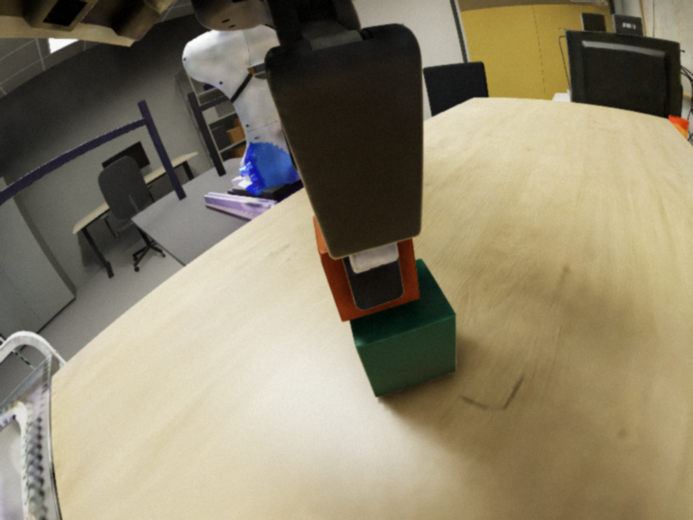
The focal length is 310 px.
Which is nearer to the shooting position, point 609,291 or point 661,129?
point 609,291

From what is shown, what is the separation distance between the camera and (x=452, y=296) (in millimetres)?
214

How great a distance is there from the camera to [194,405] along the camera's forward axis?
0.186 metres

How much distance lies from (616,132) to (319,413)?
27.60 inches

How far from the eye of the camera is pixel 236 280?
1.008 feet

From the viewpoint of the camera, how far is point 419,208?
76 mm

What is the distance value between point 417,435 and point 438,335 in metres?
0.056

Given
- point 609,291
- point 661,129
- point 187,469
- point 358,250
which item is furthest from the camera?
point 661,129

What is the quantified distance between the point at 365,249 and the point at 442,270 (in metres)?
0.171

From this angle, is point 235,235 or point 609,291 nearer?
point 609,291

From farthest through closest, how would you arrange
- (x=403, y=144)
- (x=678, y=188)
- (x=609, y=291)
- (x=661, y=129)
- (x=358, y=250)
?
1. (x=661, y=129)
2. (x=678, y=188)
3. (x=609, y=291)
4. (x=358, y=250)
5. (x=403, y=144)

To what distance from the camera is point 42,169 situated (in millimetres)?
452

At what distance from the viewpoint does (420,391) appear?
0.161m

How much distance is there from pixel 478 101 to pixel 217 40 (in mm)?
743

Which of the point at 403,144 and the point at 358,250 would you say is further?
the point at 358,250

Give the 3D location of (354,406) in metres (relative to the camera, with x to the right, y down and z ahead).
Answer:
(0.004, 0.085, 0.164)

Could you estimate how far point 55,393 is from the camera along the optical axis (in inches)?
8.56

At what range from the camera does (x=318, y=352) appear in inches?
8.04

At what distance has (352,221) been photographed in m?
0.075

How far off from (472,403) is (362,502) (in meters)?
0.078

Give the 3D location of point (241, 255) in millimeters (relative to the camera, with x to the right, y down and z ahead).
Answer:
(-125, -5, 349)

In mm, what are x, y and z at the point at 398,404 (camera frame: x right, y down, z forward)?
(29, 81, 157)
